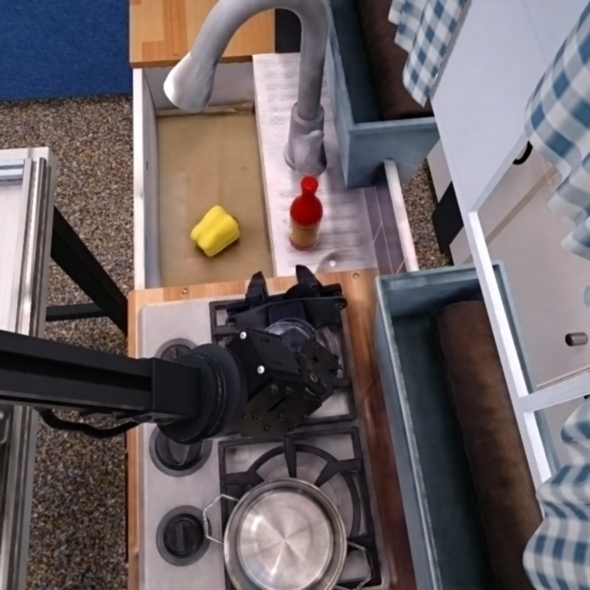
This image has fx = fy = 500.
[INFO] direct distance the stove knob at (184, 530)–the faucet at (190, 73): 39.1 centimeters
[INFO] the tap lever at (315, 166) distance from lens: 54.4 centimeters
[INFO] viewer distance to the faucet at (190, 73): 42.3 centimeters
